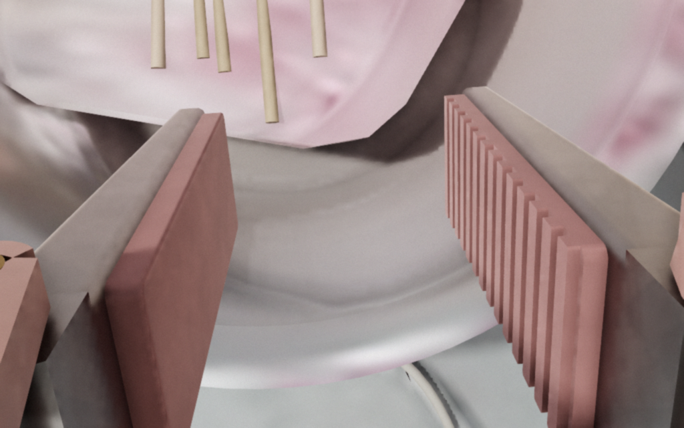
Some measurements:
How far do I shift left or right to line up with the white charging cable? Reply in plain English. Around 4.8 centimeters to the right.
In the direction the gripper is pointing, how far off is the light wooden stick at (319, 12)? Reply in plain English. 12.5 centimeters ahead.
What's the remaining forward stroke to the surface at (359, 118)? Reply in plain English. The surface at (359, 118) is 11.6 centimeters ahead.
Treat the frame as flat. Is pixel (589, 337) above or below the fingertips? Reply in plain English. Pixel (589, 337) appears below the fingertips in the frame.
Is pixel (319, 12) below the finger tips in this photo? No.
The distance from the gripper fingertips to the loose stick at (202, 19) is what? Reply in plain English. I estimate 13.3 centimeters.
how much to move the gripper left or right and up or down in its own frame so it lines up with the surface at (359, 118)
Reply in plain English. Move the gripper 1.1 centimeters to the right and 2.3 centimeters down.
